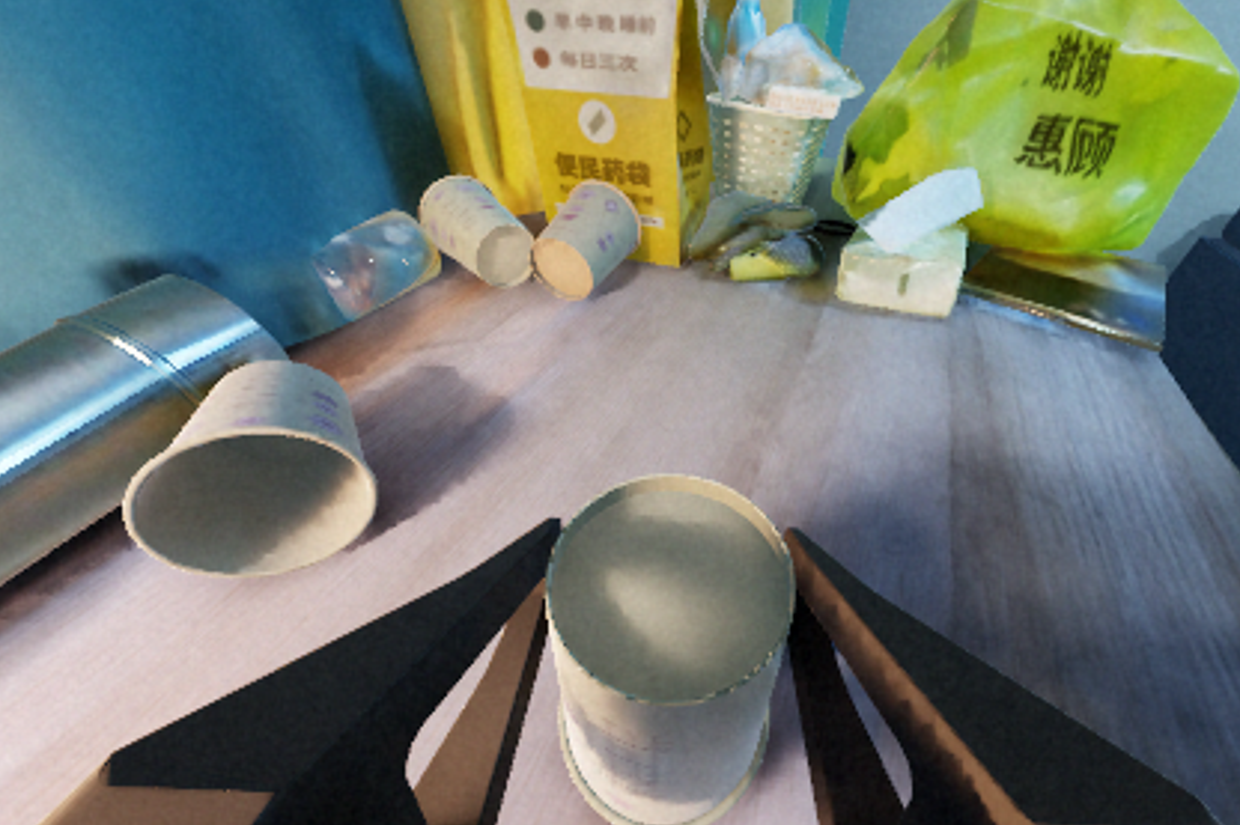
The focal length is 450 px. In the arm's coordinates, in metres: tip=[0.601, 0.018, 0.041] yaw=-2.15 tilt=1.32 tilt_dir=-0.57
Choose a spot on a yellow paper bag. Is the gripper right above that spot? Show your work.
Yellow paper bag: at (606, 10)
Going straight down, the gripper lands at: (668, 670)
Error right in the image ≈ -0.066 m
Error up in the image ≈ 0.358 m
Image right, in the arm's axes = (cos(yaw), sin(yaw)) = (cos(-2.15), sin(-2.15)) = (-0.547, -0.837)
Image up, in the arm's axes = (-sin(yaw), cos(yaw)) = (0.837, -0.547)
Move = error right * image right + error up * image up = -0.066 * (-0.547, -0.837) + 0.358 * (0.837, -0.547) = (0.336, -0.141) m
Goal = tip + move = (0.601, 0.018) + (0.336, -0.141) = (0.937, -0.123) m
Distance to move = sqrt(0.336^2 + (-0.141)^2) = 0.364 m
Lined up (within 0.02 m)? 0.364 >= 0.02, so no
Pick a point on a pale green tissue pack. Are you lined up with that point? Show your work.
Pale green tissue pack: at (907, 233)
Going straight down, the gripper lands at: (668, 670)
Error right in the image ≈ 0.168 m
Error up in the image ≈ 0.294 m
Image right, in the arm's axes = (cos(yaw), sin(yaw)) = (cos(-2.15), sin(-2.15)) = (-0.547, -0.837)
Image up, in the arm's axes = (-sin(yaw), cos(yaw)) = (0.837, -0.547)
Move = error right * image right + error up * image up = 0.168 * (-0.547, -0.837) + 0.294 * (0.837, -0.547) = (0.154, -0.301) m
Goal = tip + move = (0.601, 0.018) + (0.154, -0.301) = (0.755, -0.283) m
Distance to move = sqrt(0.154^2 + (-0.301)^2) = 0.338 m
Lined up (within 0.02 m)? 0.338 >= 0.02, so no
